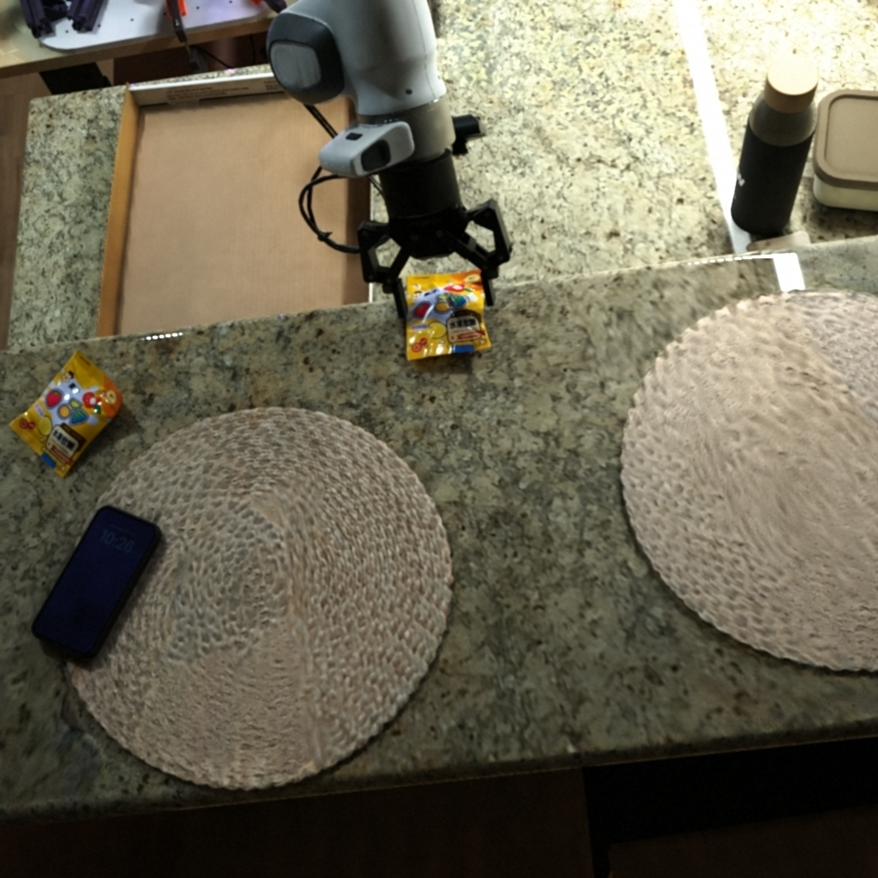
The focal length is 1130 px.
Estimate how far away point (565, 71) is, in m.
1.455
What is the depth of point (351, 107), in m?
1.468
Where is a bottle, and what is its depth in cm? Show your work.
Location: (774, 130)
Edges: (740, 157), (804, 170)
Apparent size = √((804 − 740)² + (170 − 157)²) = 65 px
Real size ≈ 7.0 cm
Distance from the camera = focal length × real size ÷ apparent size = 1130 × 7.0 ÷ 65 = 121.7 cm
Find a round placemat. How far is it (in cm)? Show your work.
Location: (252, 559)
Edges: (241, 789), (279, 407)
Apparent size = √((279 − 241)² + (789 − 407)²) = 384 px
Real size ≈ 37.6 cm
Distance from the camera = focal length × real size ÷ apparent size = 1130 × 37.6 ÷ 384 = 110.6 cm
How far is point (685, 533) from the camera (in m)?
1.057
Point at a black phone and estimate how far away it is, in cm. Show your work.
Location: (88, 587)
Edges: (59, 648), (133, 514)
Apparent size = √((133 − 59)² + (648 − 514)²) = 153 px
Real size ≈ 14.4 cm
Distance from the camera = focal length × real size ÷ apparent size = 1130 × 14.4 ÷ 153 = 106.4 cm
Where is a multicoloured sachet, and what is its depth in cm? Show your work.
Location: (63, 430)
Edges: (36, 451), (105, 375)
Apparent size = √((105 − 36)² + (451 − 375)²) = 103 px
Real size ≈ 10.8 cm
Distance from the camera = focal length × real size ÷ apparent size = 1130 × 10.8 ÷ 103 = 118.5 cm
